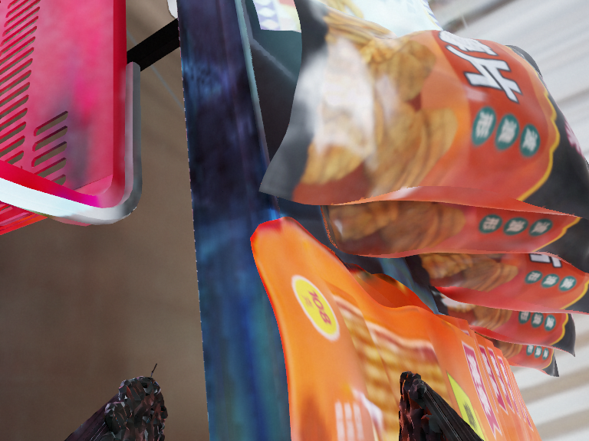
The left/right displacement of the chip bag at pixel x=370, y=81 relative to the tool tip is 3.1cm right.
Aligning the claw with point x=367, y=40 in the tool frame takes 3.1cm right and 5.5cm up.
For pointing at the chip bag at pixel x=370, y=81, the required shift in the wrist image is up.
